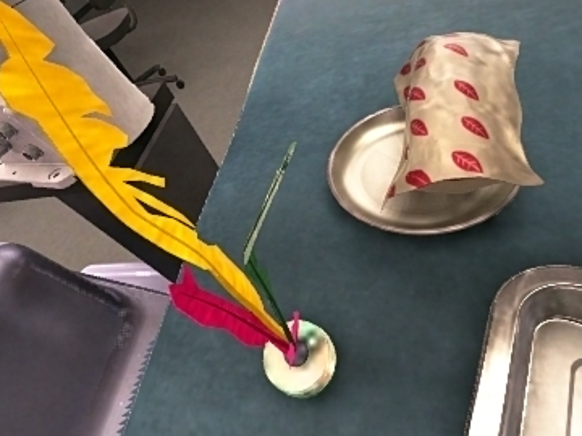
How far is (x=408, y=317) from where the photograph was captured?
0.181 metres

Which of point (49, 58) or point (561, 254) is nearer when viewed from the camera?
point (561, 254)

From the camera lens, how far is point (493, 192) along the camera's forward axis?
0.206m

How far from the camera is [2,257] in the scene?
0.297 metres

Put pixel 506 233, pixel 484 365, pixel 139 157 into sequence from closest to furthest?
pixel 484 365
pixel 506 233
pixel 139 157

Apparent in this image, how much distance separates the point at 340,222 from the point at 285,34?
14.04 inches

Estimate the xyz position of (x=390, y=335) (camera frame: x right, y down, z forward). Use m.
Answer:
(0.058, 0.067, 0.178)

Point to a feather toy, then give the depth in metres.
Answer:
(303,352), 0.168 metres

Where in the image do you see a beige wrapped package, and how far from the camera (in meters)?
(476, 84), 0.197 meters

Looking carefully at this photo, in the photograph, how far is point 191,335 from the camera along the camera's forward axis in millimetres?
215

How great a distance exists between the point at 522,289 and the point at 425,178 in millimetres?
76

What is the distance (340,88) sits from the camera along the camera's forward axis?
0.339 meters

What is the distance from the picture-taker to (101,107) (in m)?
0.106

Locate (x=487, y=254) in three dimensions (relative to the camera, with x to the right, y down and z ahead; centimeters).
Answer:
(12.1, 2.2, 18.9)

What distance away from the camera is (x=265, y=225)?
0.254m

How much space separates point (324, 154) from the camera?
0.931 ft

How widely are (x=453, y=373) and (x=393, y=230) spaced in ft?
0.278

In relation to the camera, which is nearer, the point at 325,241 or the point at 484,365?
the point at 484,365

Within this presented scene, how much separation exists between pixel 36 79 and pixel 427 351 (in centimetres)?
19.6
